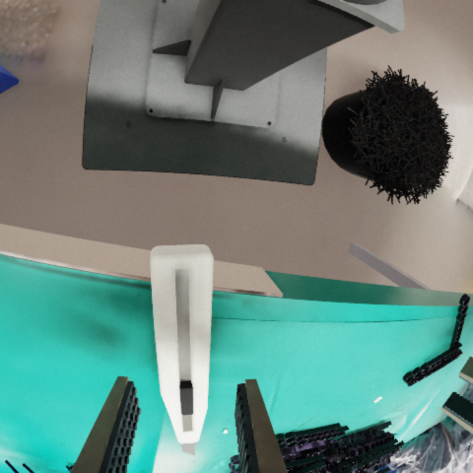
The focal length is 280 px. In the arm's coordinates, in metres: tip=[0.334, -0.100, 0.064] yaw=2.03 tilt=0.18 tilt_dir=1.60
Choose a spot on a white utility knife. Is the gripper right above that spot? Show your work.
White utility knife: pixel (183, 331)
Where the gripper would land: (182, 366)
Gap right in the picture ≈ 0.001 m
Gap up in the picture ≈ 0.020 m
Picture right, in the arm's axes = (cos(yaw), sin(yaw)) = (cos(2.03), sin(2.03)) = (-0.443, 0.896)
Picture up, in the arm's axes = (-sin(yaw), cos(yaw)) = (-0.896, -0.443)
Move = gap right × picture right + gap up × picture up = 0.001 × (-0.443, 0.896) + 0.020 × (-0.896, -0.443) = (-0.018, -0.008) m
New position = tip + move = (0.334, -0.100) + (-0.018, -0.008) = (0.316, -0.108) m
Distance to move = √((-0.018)² + (-0.008)²) = 0.01970 m
Lined up (within 0.02 m)? 0.01970 < 0.02, so yes
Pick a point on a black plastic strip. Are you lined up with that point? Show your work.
Black plastic strip: pixel (330, 436)
Where the gripper would land: (182, 366)
Gap right in the picture ≈ 0.111 m
Gap up in the picture ≈ -0.115 m
Picture right, in the arm's axes = (cos(yaw), sin(yaw)) = (cos(2.03), sin(2.03)) = (-0.443, 0.896)
Picture up, in the arm's axes = (-sin(yaw), cos(yaw)) = (-0.896, -0.443)
Move = gap right × picture right + gap up × picture up = 0.111 × (-0.443, 0.896) + (-0.115) × (-0.896, -0.443) = (0.054, 0.150) m
New position = tip + move = (0.334, -0.100) + (0.054, 0.150) = (0.388, 0.050) m
Distance to move = √(0.054² + 0.150²) = 0.159 m
Lined up (within 0.02 m)? 0.159 ≥ 0.02, so no
